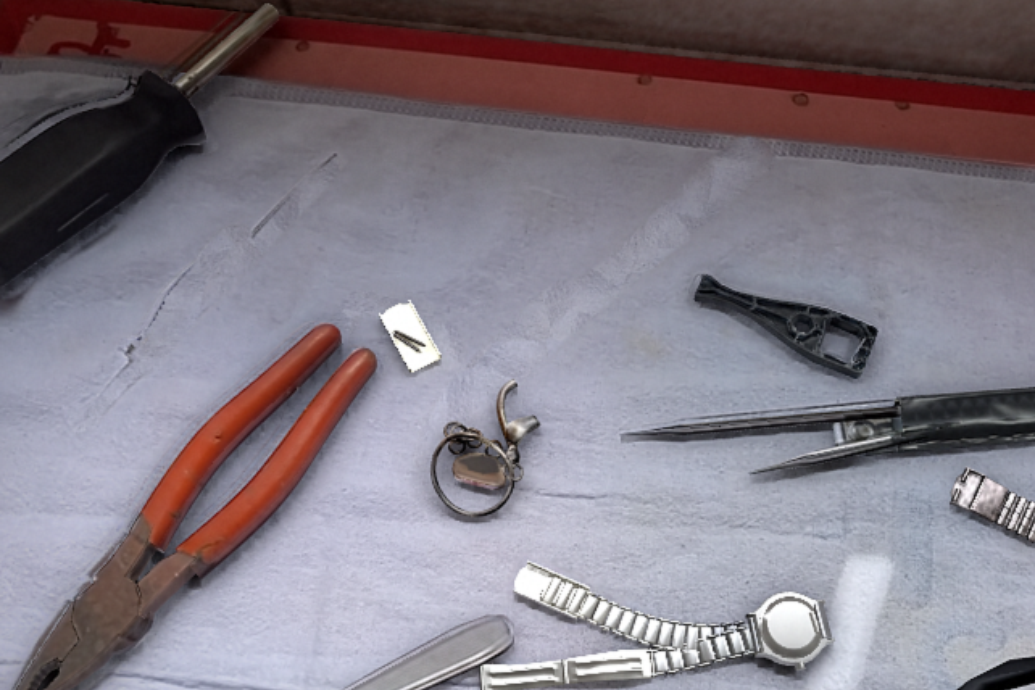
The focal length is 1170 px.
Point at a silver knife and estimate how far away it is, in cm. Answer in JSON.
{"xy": [384, 689], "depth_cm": 41.8}
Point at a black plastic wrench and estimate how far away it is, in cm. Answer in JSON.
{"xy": [806, 344], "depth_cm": 48.1}
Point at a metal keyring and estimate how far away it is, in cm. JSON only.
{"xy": [486, 465], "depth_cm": 45.2}
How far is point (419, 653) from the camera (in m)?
0.424
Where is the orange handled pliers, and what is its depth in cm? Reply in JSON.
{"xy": [92, 632], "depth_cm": 41.3}
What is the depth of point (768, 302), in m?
0.486
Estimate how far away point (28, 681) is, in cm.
40.7
